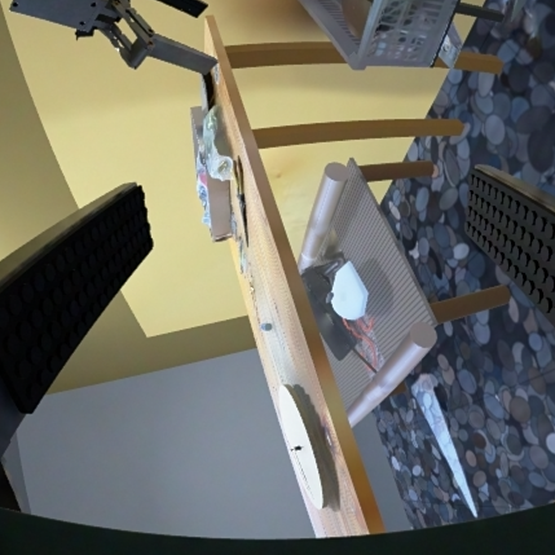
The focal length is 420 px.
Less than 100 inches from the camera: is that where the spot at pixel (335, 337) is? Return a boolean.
true
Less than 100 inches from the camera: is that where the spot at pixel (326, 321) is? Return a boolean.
true
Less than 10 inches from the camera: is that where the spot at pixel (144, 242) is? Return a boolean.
true
